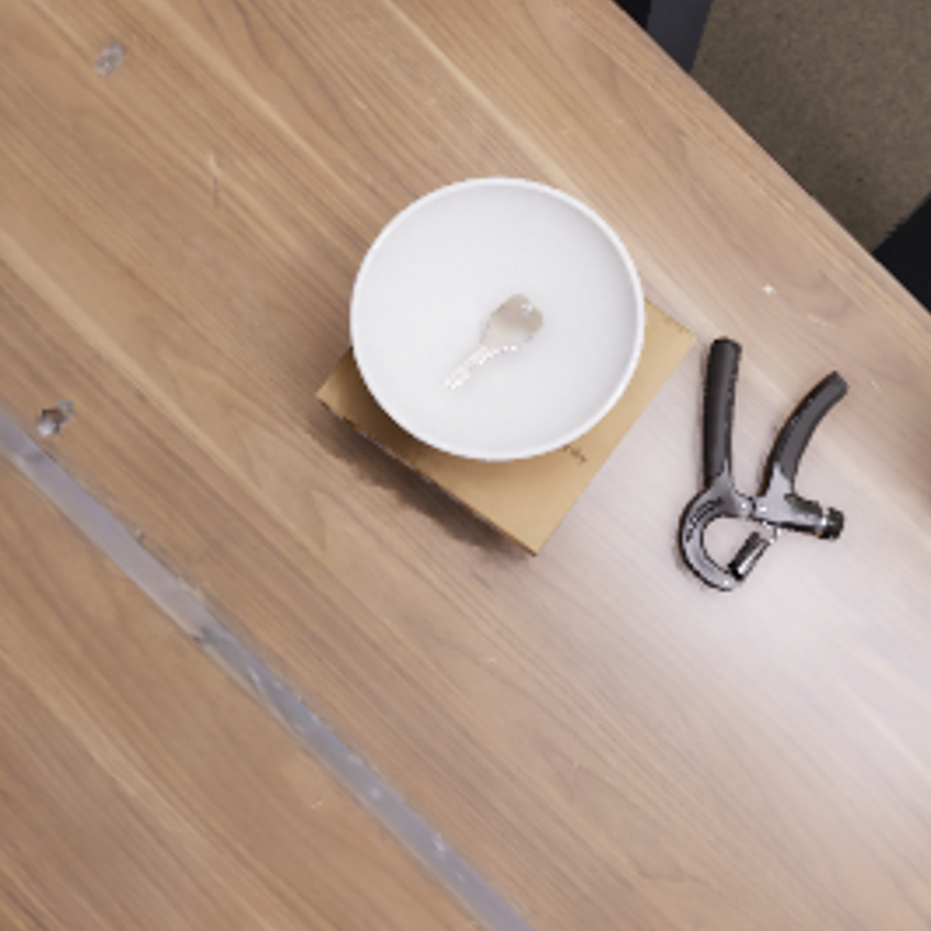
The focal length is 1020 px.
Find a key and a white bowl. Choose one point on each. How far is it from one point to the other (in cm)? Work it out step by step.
Key: at (512, 323), depth ≈ 54.7 cm
White bowl: at (400, 348), depth ≈ 52.7 cm
Gap in the image plane ≈ 5.8 cm
Depth gap = 54.7 − 52.7 = 2.0 cm
Total distance = √(gap in the image plane² + depth gap²) = √(5.8² + 2.0²) = 6.1 cm
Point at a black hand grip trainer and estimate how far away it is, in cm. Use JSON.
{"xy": [719, 421], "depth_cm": 63.6}
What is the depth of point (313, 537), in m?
0.634
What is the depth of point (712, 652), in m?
0.645
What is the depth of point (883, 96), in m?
1.621
